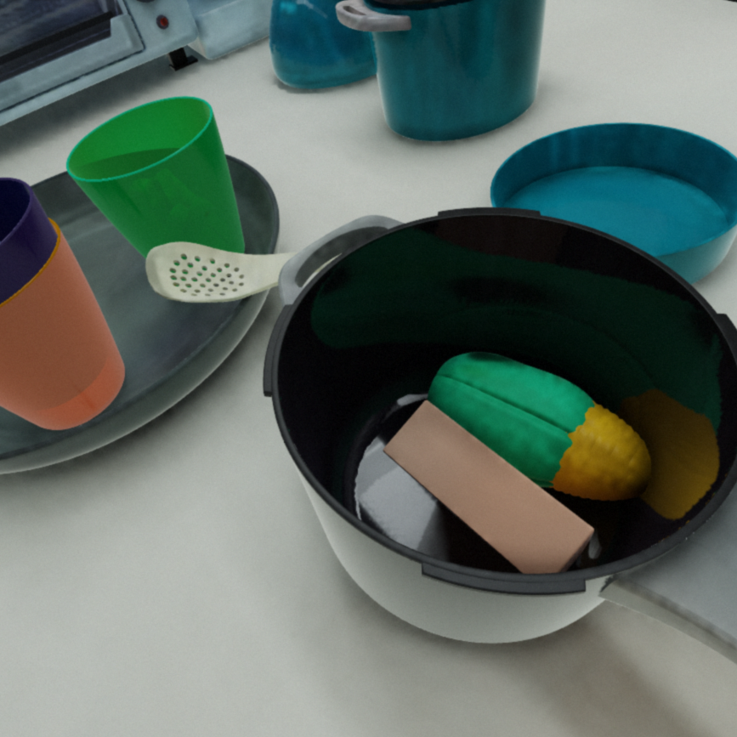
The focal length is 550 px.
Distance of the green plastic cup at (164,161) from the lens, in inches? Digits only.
9.6
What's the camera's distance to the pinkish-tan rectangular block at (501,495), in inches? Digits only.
4.8
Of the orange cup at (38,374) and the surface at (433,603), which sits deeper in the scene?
orange cup at (38,374)
